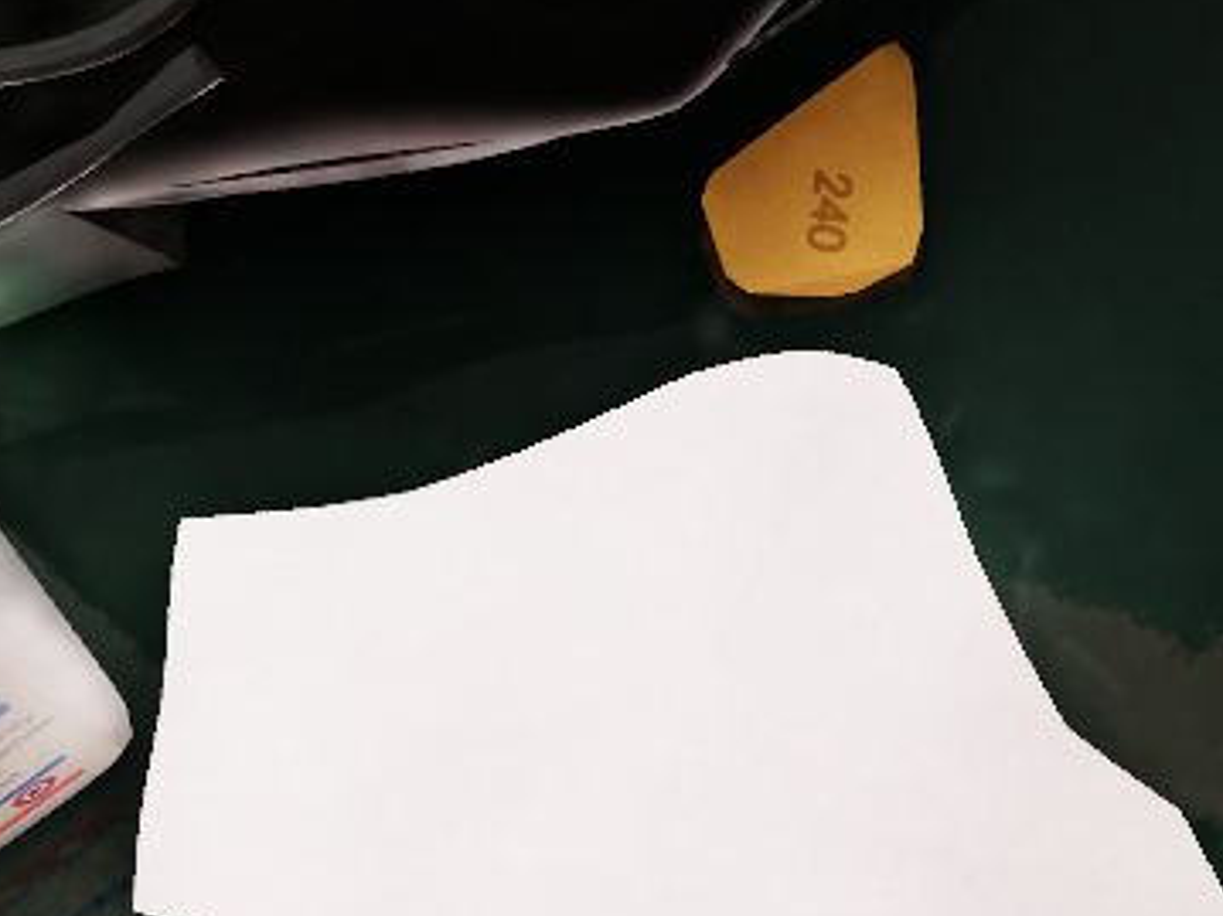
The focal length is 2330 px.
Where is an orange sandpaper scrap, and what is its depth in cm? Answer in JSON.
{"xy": [829, 195], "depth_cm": 39.0}
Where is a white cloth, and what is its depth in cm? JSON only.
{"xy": [730, 611], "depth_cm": 36.1}
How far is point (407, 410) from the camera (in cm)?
37.8
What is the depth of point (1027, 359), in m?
0.39
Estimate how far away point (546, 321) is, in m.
0.39
